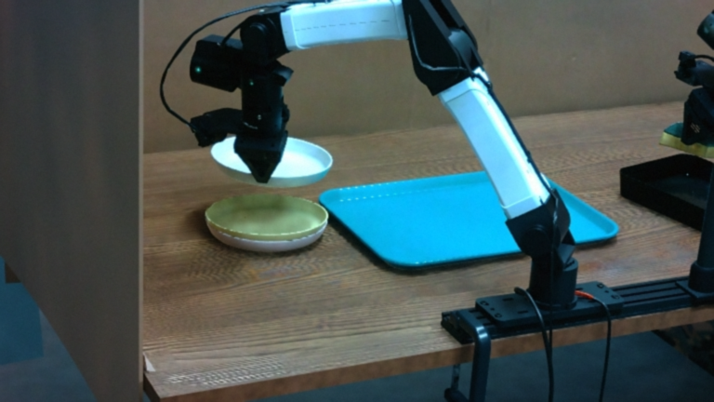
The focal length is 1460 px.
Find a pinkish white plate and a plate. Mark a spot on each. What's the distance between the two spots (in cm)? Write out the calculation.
Pinkish white plate: pixel (227, 238), depth ~ 214.3 cm
Plate: pixel (283, 222), depth ~ 222.7 cm
Gap in the image plane ~ 8.1 cm
Depth gap = 222.7 - 214.3 = 8.4 cm
Distance = sqrt(gap in the image plane**2 + depth gap**2) = sqrt(8.1**2 + 8.4**2) = 11.7 cm
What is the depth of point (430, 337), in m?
1.93
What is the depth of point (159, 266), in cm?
208.2
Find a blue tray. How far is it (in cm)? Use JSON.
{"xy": [395, 226], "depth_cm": 225.7}
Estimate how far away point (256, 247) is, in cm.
213.2
